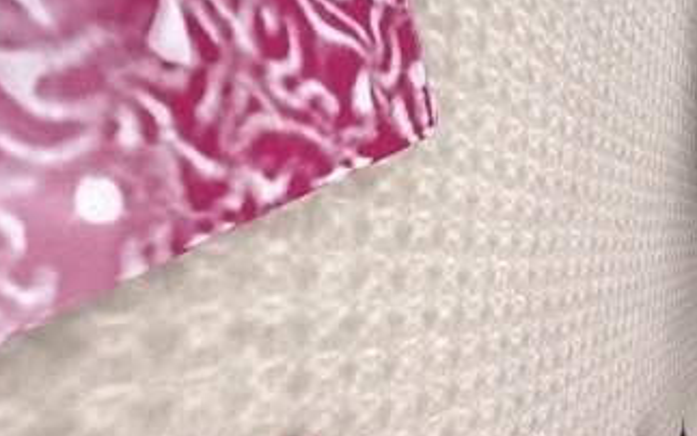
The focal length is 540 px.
Q1. Guess how far point [91, 139] is from the lens.
A1. 1.9 inches

Q2. Along the viewing direction, how far away is point [152, 227]?
A2. 2.1 inches

Q3. how far away is point [115, 262] from the camera in this shot
A3. 2.0 inches

